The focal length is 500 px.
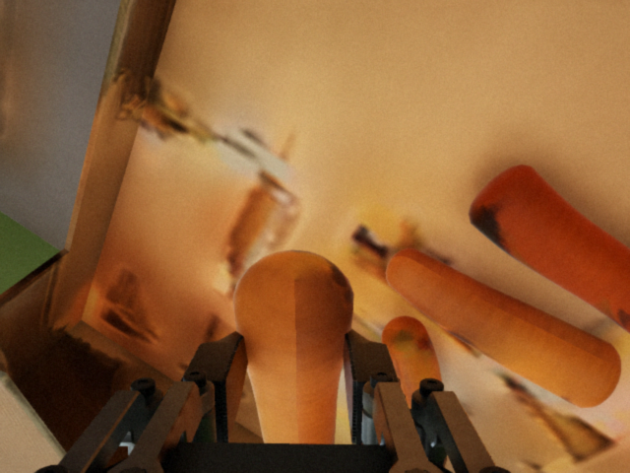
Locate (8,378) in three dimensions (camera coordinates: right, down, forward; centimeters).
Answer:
(-15.4, 7.2, 25.1)

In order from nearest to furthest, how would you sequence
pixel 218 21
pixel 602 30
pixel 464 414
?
pixel 464 414, pixel 602 30, pixel 218 21

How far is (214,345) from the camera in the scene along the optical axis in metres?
0.166

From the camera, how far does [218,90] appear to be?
0.273m

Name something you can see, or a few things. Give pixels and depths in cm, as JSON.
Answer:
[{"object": "orange carrot", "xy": [294, 364], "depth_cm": 17.6}]

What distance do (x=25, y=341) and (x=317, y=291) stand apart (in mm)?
267

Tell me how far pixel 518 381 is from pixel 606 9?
0.692 ft

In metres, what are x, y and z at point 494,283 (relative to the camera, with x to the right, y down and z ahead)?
(0.100, 0.026, 0.279)

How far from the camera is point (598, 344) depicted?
0.867 feet

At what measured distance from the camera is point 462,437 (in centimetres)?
10.2

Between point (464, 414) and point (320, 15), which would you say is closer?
point (464, 414)

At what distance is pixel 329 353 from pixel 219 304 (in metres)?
0.197

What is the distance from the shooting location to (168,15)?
257 mm

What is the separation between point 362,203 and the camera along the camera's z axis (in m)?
0.280

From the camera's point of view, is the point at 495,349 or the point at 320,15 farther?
the point at 495,349

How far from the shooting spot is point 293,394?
0.630 ft

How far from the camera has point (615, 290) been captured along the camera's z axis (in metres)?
0.225

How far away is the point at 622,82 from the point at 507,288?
0.118 meters
